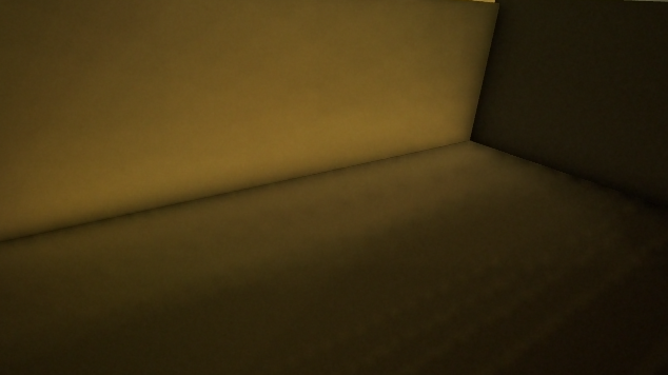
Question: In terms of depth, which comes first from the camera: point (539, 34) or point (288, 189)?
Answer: Point (288, 189).

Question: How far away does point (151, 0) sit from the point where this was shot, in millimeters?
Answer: 143 mm.

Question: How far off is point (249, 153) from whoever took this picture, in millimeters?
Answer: 193 mm.

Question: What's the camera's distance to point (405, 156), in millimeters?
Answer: 261 mm.

